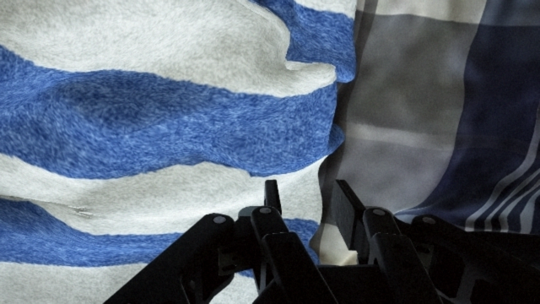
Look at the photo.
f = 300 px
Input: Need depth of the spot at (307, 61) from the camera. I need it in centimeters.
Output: Roughly 17.2 centimeters from the viewpoint.
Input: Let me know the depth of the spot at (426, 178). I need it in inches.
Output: It's 8.3 inches away.
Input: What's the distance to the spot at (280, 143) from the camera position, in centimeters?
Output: I'd estimate 18.6 centimeters.
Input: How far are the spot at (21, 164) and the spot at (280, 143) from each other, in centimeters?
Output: It comes to 15.0 centimeters.
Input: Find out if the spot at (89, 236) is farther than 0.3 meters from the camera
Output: no
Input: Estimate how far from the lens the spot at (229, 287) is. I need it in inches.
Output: Roughly 8.4 inches from the viewpoint.
